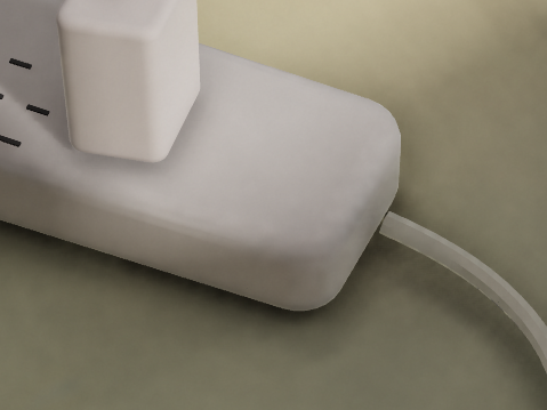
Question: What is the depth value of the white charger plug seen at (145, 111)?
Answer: 0.540 m, roughly.

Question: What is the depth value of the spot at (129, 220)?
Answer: 0.557 m, roughly.

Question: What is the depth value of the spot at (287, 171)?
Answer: 0.558 m, roughly.

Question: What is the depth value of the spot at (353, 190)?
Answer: 0.554 m, roughly.

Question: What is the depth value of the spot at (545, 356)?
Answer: 0.539 m, roughly.

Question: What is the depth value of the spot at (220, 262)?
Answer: 0.556 m, roughly.

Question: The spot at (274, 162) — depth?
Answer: Roughly 0.559 m.

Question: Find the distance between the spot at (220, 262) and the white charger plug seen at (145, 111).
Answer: Estimated: 0.042 m.

